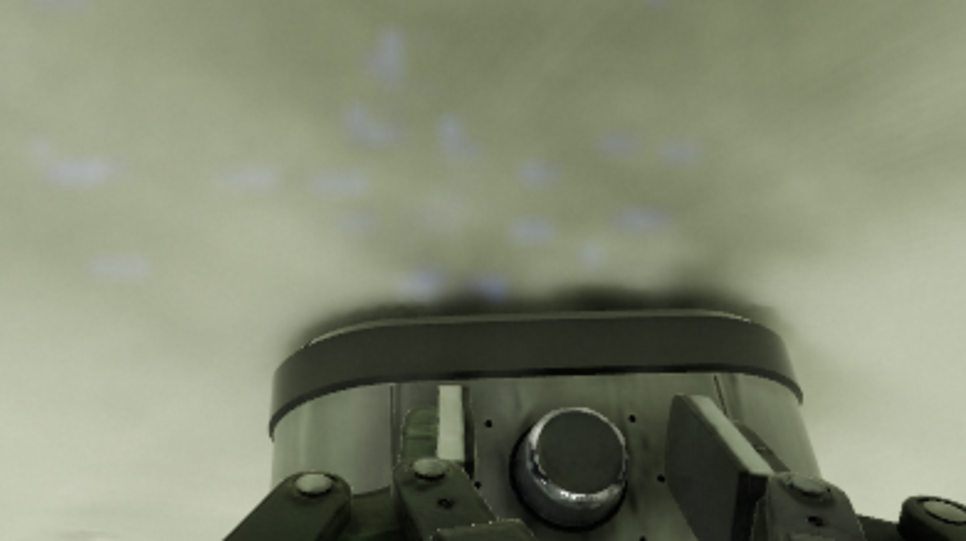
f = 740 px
distance left right from fingers to the surface at (448,344)?
(a) left: 2.6cm
(b) right: 2.6cm
Answer: a
So how far away from us is the surface at (448,344) in this picture?
(a) 18.3cm
(b) 66.8cm
(c) 127.5cm
(d) 35.0cm
Answer: a
From the camera's perspective on the wrist, up or down to point at the surface at (448,344)?
(a) down
(b) up
Answer: b
